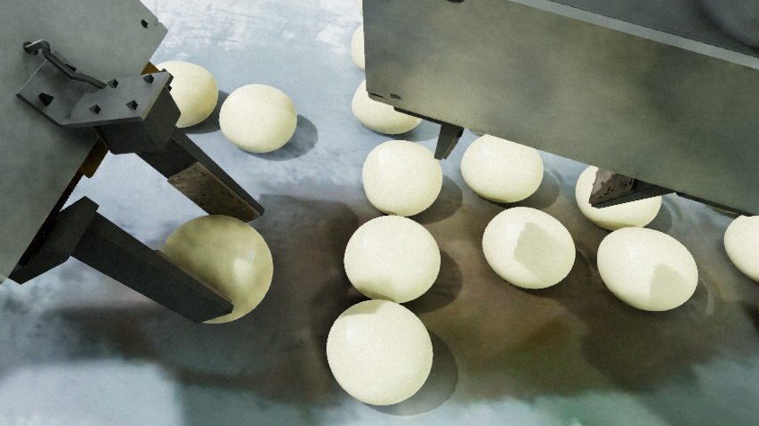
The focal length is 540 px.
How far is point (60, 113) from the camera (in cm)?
20.1
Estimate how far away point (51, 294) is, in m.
0.32
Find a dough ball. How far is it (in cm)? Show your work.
Location: (388, 263)
Edge pixels: (345, 251), (439, 266)
Size in the image = √((439 − 345)² + (266 − 251)²) = 95 px
Actual size ≈ 5.9 cm
Depth = focal length × actual size ÷ size in the image = 540 × 5.9 ÷ 95 = 33.5 cm
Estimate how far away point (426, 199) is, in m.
0.38
